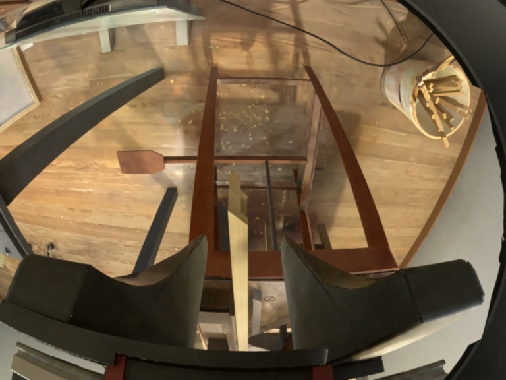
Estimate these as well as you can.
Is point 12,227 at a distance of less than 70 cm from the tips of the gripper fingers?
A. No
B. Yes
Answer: B. Yes
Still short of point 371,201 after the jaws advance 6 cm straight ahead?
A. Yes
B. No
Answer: A. Yes
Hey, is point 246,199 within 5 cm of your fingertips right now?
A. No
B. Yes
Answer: B. Yes
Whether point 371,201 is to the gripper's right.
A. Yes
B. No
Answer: A. Yes
